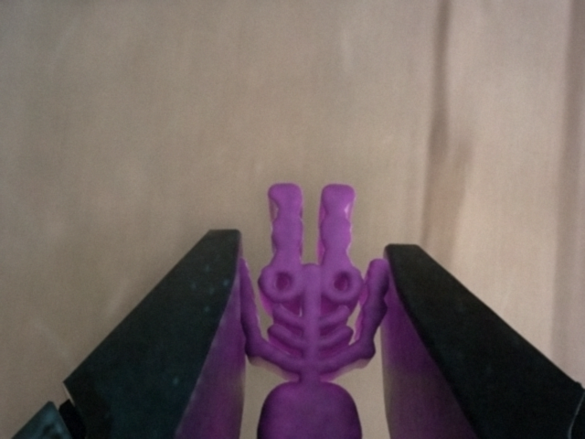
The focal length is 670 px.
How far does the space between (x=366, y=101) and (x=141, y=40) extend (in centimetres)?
4.8

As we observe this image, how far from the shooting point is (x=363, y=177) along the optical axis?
13.3 centimetres

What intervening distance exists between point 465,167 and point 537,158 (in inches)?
1.04

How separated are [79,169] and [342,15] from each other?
62mm

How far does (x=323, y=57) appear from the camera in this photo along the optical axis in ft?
0.423

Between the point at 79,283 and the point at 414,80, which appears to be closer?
the point at 79,283

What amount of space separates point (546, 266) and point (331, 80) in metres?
0.077

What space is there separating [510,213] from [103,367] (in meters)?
0.125

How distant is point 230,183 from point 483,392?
7.2cm

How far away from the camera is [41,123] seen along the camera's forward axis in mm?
99

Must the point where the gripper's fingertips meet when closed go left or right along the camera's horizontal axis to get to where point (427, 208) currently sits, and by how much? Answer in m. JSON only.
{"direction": "right", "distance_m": 0.027}

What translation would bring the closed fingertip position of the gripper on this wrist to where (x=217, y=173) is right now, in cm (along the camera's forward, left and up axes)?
(2.9, 1.5, 1.4)

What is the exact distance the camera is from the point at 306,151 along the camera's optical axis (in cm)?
12.6

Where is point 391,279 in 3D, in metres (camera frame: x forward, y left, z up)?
(0.074, -0.011, -0.007)

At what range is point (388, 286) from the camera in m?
0.077

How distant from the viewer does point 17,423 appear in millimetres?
95

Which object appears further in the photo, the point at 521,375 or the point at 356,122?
the point at 356,122

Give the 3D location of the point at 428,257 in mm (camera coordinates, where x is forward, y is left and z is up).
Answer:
(79, -16, -4)

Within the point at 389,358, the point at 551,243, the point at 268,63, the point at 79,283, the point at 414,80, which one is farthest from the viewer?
the point at 551,243

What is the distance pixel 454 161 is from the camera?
149 mm

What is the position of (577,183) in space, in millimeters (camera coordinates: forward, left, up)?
(175, -75, 9)

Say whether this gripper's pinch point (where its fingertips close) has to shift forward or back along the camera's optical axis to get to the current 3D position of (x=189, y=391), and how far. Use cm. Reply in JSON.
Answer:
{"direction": "back", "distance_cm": 3.4}

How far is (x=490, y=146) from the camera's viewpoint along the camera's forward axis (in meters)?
0.156

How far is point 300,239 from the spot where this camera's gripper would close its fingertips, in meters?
0.008

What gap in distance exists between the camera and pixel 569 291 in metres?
0.171

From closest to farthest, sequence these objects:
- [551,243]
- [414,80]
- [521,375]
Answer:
1. [521,375]
2. [414,80]
3. [551,243]
